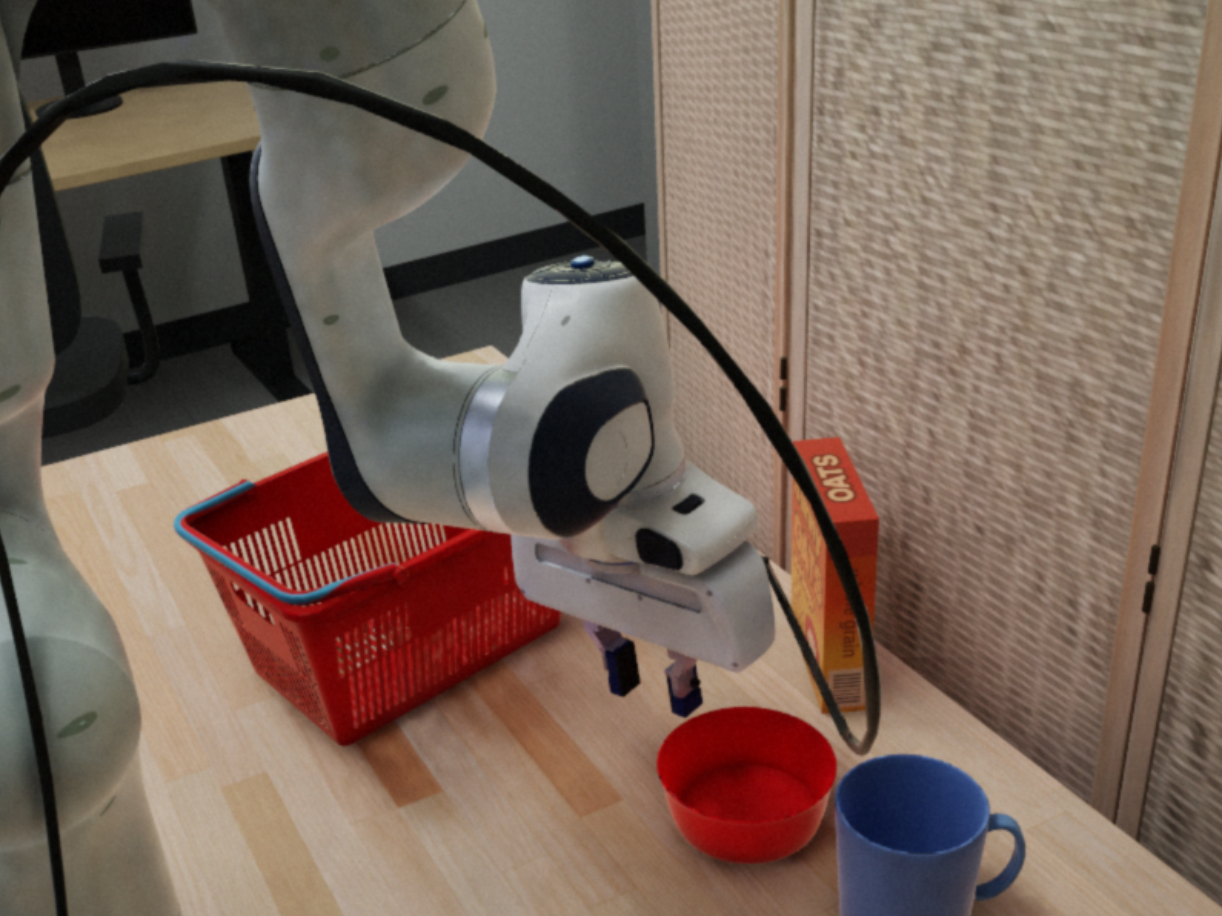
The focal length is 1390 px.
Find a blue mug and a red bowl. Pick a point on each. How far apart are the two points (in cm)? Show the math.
Blue mug: pixel (892, 866), depth ~ 79.6 cm
Red bowl: pixel (717, 790), depth ~ 99.2 cm
Gap in the image plane ~ 7.7 cm
Depth gap = 99.2 - 79.6 = 19.6 cm
Distance = sqrt(gap in the image plane**2 + depth gap**2) = sqrt(7.7**2 + 19.6**2) = 21.1 cm
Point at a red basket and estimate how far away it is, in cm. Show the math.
Position in the image: (443, 632)
Opposite edges: (304, 461), (438, 694)
Span in the image = sqrt((438 - 304)**2 + (694 - 461)**2) = 269 px
Physical span ~ 22.8 cm
Depth = focal length * physical span / span in the image = 1390 * 22.8 / 269 = 117.8 cm
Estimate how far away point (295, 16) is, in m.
0.566
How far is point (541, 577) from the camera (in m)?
0.960
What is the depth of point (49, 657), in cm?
51.4
